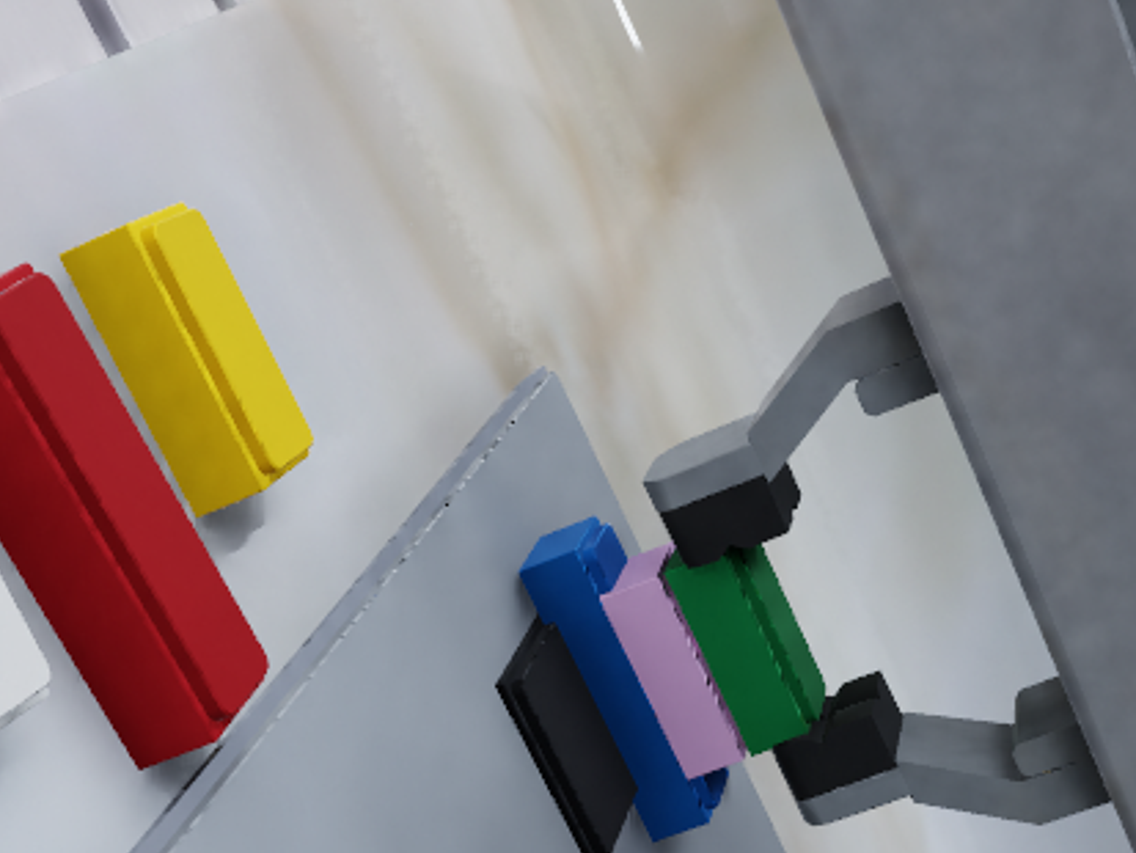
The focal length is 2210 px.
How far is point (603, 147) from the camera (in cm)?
46.4
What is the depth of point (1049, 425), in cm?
29.7
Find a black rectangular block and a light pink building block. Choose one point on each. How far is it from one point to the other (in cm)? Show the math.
Black rectangular block: pixel (551, 686), depth: about 31.9 cm
Light pink building block: pixel (683, 675), depth: about 33.1 cm
Difference in the image plane: about 1.9 cm
Depth difference = 33.1 - 31.9 = 1.2 cm
Distance = sqrt(difference in the image plane^2 + depth difference^2) = sqrt(1.9^2 + 1.2^2) = 2.2 cm
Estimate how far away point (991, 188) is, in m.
0.285
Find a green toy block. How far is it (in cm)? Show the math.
Location: (766, 678)
Edges: (714, 561), (797, 736)
Apparent size = sqrt((797 - 714)^2 + (736 - 561)^2) = 194 px
Real size: about 3.0 cm
Distance from the camera = focal length * real size / apparent size = 2210 * 3.0 / 194 = 34.2 cm
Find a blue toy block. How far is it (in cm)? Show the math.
Location: (606, 670)
Edges: (556, 531), (703, 824)
Apparent size = sqrt((703 - 556)^2 + (824 - 531)^2) = 328 px
Real size: about 5.0 cm
Distance from the camera = focal length * real size / apparent size = 2210 * 5.0 / 328 = 33.7 cm
